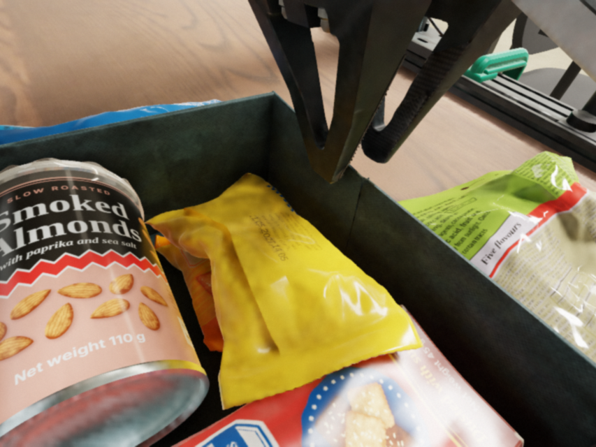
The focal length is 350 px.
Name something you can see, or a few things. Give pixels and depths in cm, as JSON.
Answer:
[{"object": "yellow packet", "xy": [265, 320], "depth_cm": 11.7}]

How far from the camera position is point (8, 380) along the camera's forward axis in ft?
0.289

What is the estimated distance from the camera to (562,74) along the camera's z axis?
49.69 inches

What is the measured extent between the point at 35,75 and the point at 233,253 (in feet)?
1.084

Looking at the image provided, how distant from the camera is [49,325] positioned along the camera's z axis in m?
0.096

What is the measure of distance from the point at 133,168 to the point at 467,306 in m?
0.160

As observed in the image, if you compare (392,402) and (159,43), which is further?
(159,43)

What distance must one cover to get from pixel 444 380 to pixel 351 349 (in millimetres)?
35

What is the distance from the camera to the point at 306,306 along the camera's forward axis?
0.391 ft

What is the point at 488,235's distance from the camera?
0.660 ft

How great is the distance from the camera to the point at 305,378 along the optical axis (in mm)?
109

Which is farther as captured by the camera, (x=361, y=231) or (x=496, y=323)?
(x=361, y=231)

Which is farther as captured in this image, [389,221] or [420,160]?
[420,160]

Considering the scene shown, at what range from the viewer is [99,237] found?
12.4 centimetres

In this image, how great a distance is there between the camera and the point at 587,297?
186mm

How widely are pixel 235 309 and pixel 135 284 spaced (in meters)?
0.034

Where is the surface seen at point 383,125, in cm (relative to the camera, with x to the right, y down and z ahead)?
(3.8, -4.4, 16.0)

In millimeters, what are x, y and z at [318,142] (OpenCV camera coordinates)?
(8, -33, 144)
